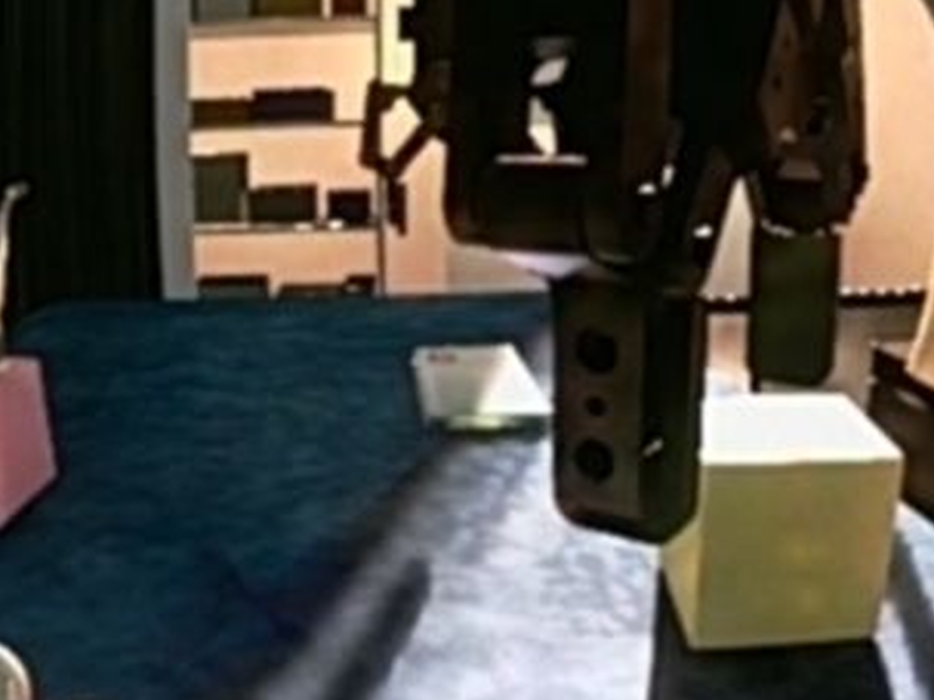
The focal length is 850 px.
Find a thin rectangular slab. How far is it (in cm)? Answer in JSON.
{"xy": [463, 374], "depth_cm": 57.9}
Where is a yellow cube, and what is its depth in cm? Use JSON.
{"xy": [821, 556], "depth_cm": 25.9}
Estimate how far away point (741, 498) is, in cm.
25.9
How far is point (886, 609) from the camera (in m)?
0.279
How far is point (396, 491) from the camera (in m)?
0.408
